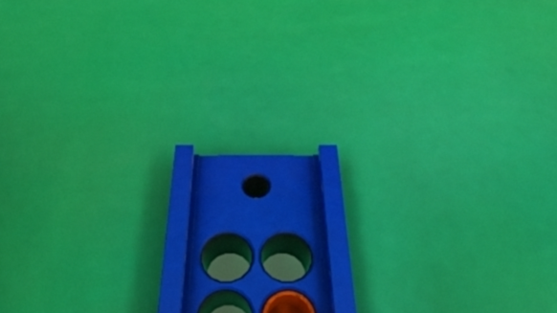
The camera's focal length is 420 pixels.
**Is the camera closer to point column 296, row 216 than to point column 324, row 124? Yes or no?**
Yes.

**Is the camera closer to the blue tray @ column 238, row 257 than to point column 169, row 109? Yes or no?**
Yes.

**Is the camera closer to point column 185, row 87 than to point column 186, row 268? Yes or no?**
No.

**I'd like the distance from the camera to point column 98, row 110. (in metres)**
0.208 m.

**Compute the norm of the vector from point column 185, row 87 to point column 98, row 110. (in metres)**
0.045 m.

**Measure point column 324, row 124 to the blue tray @ column 238, row 257, straight line. (in metres)**
0.081 m.

